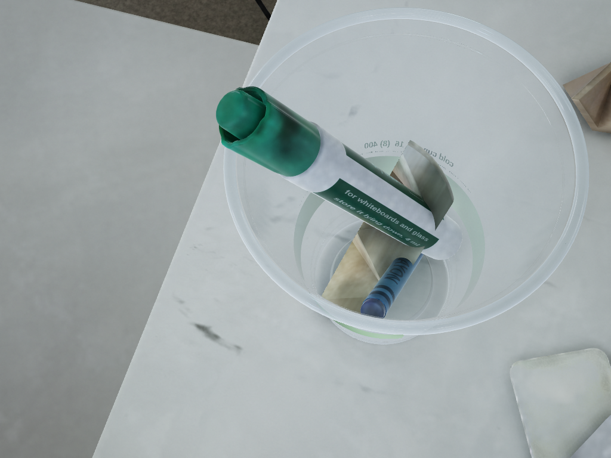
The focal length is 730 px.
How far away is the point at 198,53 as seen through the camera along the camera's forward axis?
58.8 cm

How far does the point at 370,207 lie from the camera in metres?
0.22

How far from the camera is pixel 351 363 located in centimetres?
27.9

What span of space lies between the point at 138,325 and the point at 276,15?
0.856 ft

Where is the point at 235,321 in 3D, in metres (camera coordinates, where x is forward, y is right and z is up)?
(0.288, -0.028, -0.036)

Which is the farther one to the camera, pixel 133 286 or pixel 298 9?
pixel 133 286

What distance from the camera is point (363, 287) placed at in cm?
26.9

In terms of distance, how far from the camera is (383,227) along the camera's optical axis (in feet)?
0.76

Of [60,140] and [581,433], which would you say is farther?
[60,140]

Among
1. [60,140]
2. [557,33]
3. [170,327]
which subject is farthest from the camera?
[60,140]

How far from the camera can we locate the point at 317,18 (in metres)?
0.34

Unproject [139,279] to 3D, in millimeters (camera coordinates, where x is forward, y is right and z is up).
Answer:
(522, -119, -37)

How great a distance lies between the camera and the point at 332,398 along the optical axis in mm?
275

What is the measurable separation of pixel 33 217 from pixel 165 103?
0.436ft

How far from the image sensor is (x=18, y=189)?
0.55 metres

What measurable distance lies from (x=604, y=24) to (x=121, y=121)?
368 millimetres

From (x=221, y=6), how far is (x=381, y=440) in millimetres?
1515
